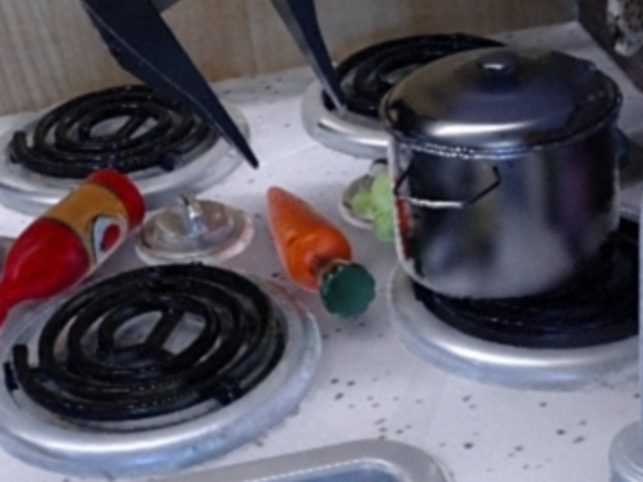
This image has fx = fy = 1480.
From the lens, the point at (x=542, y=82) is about 21.8 inches away.
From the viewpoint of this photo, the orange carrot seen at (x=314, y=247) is 24.0 inches away.
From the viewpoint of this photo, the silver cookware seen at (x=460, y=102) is 21.6 inches away.
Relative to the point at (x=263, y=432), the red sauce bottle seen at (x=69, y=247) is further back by 3.4 inches.
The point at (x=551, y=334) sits 21.8 inches from the camera.
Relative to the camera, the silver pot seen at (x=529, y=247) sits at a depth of 21.6 inches.
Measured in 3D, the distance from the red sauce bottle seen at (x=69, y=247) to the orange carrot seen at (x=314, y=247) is 4.2 inches.
